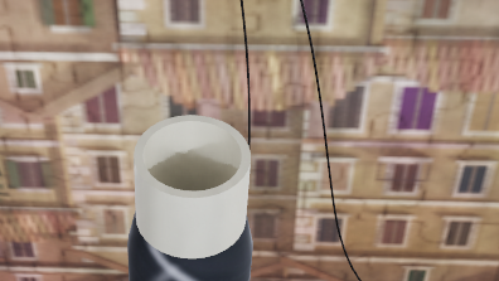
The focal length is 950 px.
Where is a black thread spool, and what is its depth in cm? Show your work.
Pixel: (199, 161)
Edges: (130, 232), (250, 232)
Size in pixels = 250 - 130 = 120 px
True size ~ 1.3 cm
Distance from the camera = focal length * true size / size in pixels = 950 * 1.3 / 120 = 10.3 cm
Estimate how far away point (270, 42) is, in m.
0.16
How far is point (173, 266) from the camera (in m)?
0.10
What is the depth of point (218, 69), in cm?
16.1
